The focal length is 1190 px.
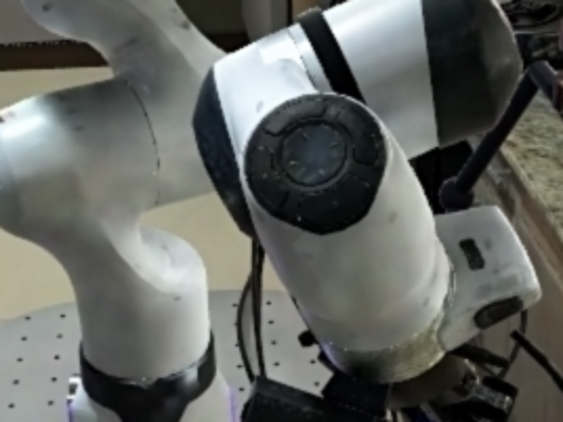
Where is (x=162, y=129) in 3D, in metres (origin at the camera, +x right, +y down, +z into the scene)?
(-0.090, -0.063, 0.906)

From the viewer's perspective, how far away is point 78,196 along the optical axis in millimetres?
885

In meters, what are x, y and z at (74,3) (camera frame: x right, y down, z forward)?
(-0.155, -0.156, 0.891)

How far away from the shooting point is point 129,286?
94.9 cm

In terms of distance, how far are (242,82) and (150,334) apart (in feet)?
1.31

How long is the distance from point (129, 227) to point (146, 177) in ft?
0.15

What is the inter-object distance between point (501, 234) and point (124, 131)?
1.088 feet

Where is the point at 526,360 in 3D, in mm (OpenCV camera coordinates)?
(350, 213, 1685)

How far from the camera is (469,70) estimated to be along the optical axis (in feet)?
2.03

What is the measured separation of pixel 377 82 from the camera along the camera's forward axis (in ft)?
2.04

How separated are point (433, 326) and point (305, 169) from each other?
0.465 ft

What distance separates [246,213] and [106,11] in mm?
331

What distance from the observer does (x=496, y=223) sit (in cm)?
68.8

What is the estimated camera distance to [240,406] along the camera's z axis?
4.068 ft

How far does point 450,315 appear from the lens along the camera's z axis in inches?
25.64

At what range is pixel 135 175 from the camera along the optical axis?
90.1cm

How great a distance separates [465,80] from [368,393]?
189 mm

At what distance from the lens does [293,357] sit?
1.31 m
